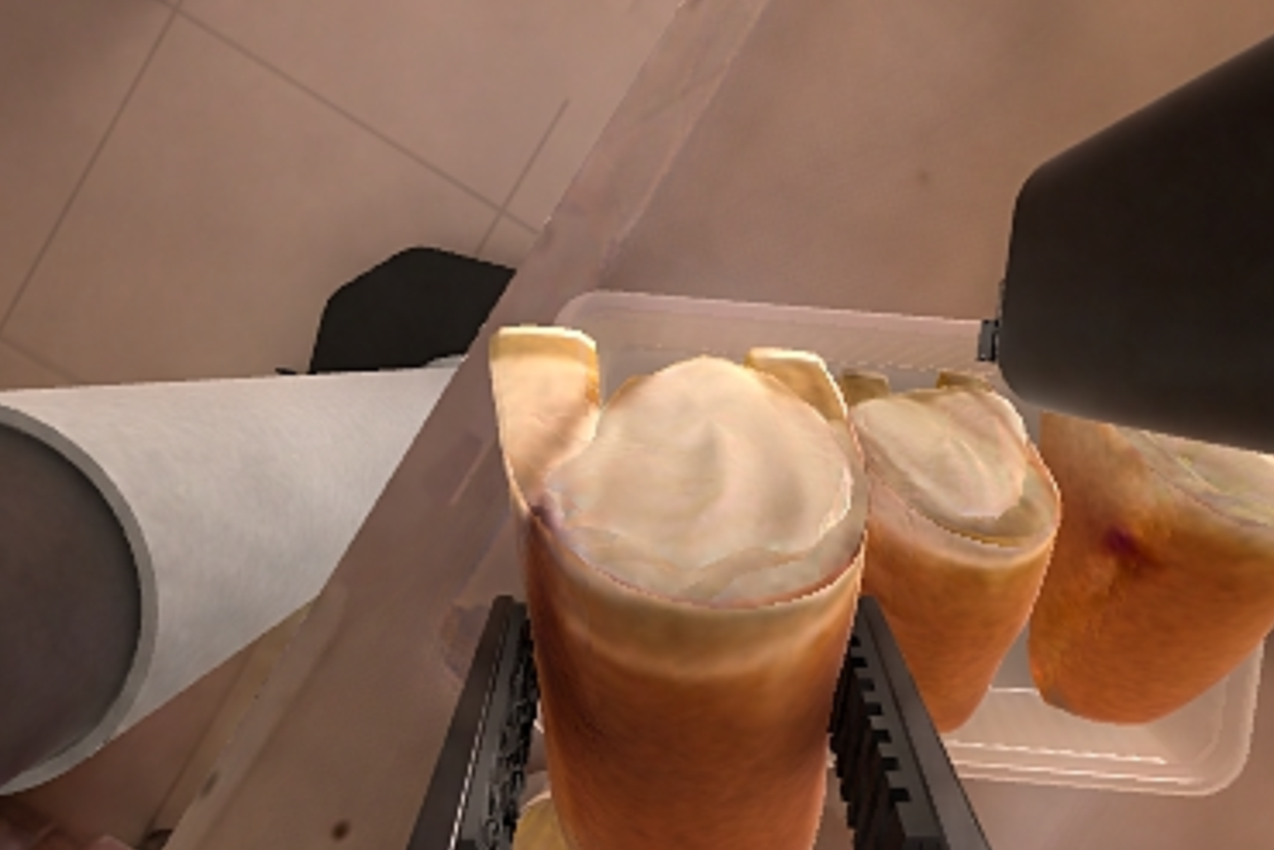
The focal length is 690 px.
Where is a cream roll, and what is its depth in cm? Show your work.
Location: (618, 504)
Opposite edges: (530, 632), (860, 585)
Size in the image = √((860 - 530)² + (632 - 585)²) = 333 px
True size ≈ 5.0 cm
Depth = focal length × true size / size in the image = 690 × 5.0 / 333 = 10.4 cm
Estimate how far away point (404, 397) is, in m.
0.674
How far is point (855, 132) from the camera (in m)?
0.219
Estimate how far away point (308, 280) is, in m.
1.121
